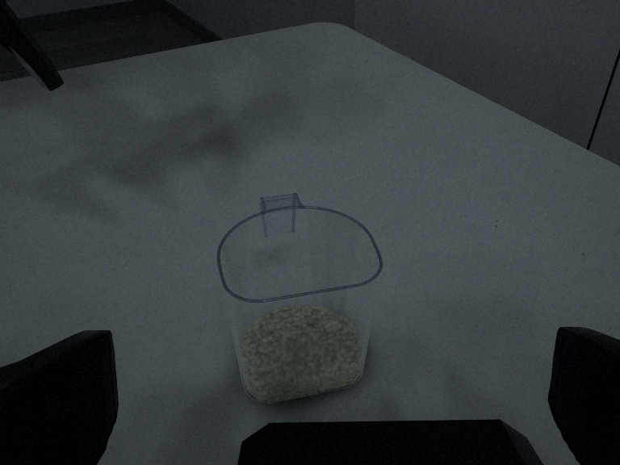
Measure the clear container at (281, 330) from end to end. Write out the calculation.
Actual span ≈ 9.9 cm
Endpoints: (286, 194), (325, 392)
Span in pixels = √((325 − 286)² + (392 − 194)²) = 202 px
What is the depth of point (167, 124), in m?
0.51
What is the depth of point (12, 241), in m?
0.38
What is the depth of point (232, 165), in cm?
45.3
